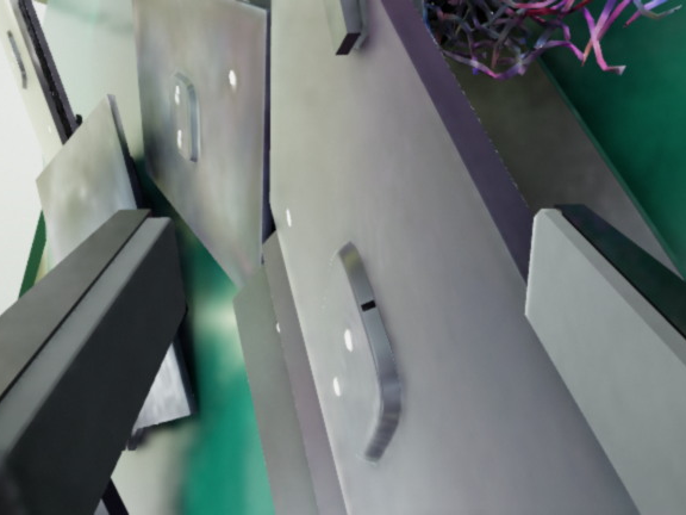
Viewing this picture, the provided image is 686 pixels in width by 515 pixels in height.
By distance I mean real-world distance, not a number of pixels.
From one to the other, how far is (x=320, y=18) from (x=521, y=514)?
0.563 ft

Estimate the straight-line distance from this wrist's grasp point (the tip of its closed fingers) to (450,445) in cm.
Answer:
8.6

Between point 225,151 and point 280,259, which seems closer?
point 280,259

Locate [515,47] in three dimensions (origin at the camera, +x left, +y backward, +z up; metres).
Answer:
(-0.074, -0.242, 0.091)

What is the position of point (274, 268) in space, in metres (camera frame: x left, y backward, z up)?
(0.052, -0.434, -0.009)

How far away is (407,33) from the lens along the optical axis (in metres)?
0.14

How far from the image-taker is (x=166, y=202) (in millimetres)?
765

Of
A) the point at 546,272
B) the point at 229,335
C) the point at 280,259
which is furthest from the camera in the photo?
the point at 229,335

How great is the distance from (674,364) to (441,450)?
0.383ft

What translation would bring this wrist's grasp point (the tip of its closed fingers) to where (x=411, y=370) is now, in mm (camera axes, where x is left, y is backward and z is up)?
(-18, -89, -33)

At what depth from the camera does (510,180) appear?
114 mm

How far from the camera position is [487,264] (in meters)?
0.11

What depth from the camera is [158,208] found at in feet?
2.58

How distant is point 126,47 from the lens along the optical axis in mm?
1016

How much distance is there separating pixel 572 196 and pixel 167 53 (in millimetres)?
480

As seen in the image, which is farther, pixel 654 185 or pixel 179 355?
pixel 179 355

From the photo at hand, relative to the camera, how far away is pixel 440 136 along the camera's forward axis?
0.406 ft

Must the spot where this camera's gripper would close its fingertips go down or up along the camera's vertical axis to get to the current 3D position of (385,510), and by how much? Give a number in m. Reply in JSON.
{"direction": "down", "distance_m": 0.099}

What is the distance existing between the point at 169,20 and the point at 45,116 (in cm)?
34.9

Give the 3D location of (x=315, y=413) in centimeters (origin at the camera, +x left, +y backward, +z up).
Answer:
(1.8, -36.8, -10.0)

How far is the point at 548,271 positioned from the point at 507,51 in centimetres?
25.6

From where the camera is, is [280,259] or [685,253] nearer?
[685,253]

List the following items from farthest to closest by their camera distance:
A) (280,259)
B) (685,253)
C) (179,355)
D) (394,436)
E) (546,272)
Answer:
(179,355)
(280,259)
(685,253)
(394,436)
(546,272)

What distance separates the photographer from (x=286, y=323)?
1.343ft

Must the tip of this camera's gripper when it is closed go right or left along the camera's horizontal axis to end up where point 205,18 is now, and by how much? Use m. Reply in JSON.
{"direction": "left", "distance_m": 0.117}

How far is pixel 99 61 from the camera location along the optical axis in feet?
3.91

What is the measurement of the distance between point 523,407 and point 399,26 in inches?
3.71
